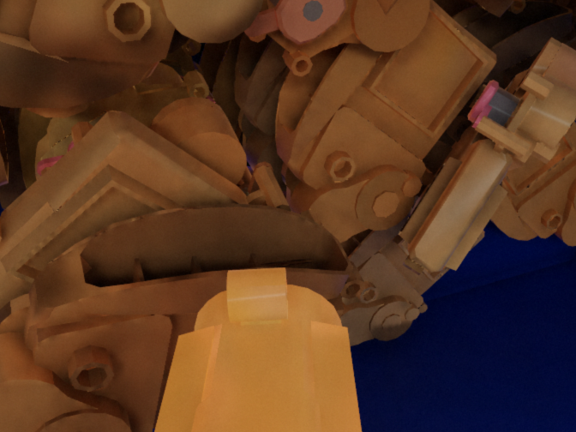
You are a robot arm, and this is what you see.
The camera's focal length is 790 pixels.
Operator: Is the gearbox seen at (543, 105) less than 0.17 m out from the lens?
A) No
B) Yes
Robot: A) No
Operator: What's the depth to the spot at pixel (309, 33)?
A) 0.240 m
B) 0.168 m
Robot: A) 0.240 m
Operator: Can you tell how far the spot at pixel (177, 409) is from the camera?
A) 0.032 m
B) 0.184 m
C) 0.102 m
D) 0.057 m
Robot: C) 0.102 m
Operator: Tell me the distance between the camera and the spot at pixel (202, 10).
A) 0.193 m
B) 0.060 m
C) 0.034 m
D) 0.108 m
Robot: A) 0.193 m
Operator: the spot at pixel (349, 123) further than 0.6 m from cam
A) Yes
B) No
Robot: B) No
